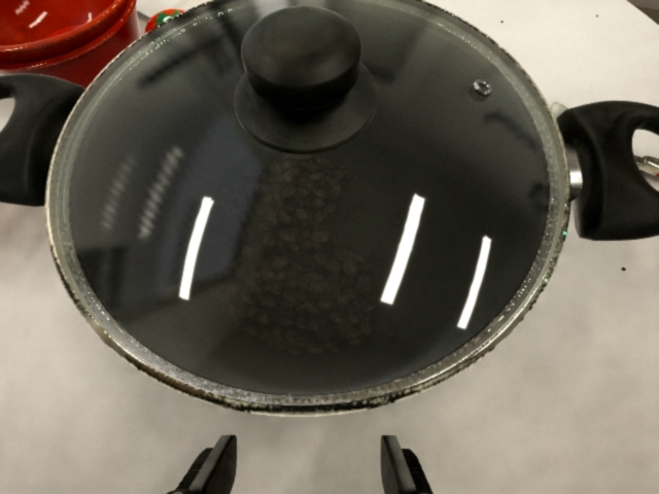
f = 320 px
Q: how do i move the hand so it points straight at point (615, 98), left/right and up/down
A. left by 11.5 in, down by 9.7 in
B. left by 11.5 in, up by 9.7 in
C. right by 11.5 in, down by 9.7 in
D. right by 11.5 in, up by 9.7 in
A: D
Q: To point my fingers straight at point (112, 374), up or down in my image?
A. down
B. up
A: B
Q: How far forward along the tool axis does point (112, 374) sit relative to the gripper's fingertips?
A. 1.2 in
B. 2.4 in
A: B
Q: Along the direction of approach, how far does point (130, 372) lie ahead of the tips?
A. 2.4 in
B. 1.0 in
C. 1.5 in
D. 3.9 in
A: A
Q: on the wrist cam picture how far up or down is point (130, 372) from where the fingers aim
Report lengths in inches.
A: Up by 0.5 in
Q: left or right for point (112, 374)
A. left
B. right
A: A
Q: How far sideways must you move the gripper to be aligned with point (130, 372)?
A. left by 5.0 in
B. right by 5.0 in
A: A
Q: What advance is still needed to bring the fingertips level with point (615, 98)?
A. 6.1 in
B. 8.6 in
C. 4.2 in
D. 12.3 in
A: A
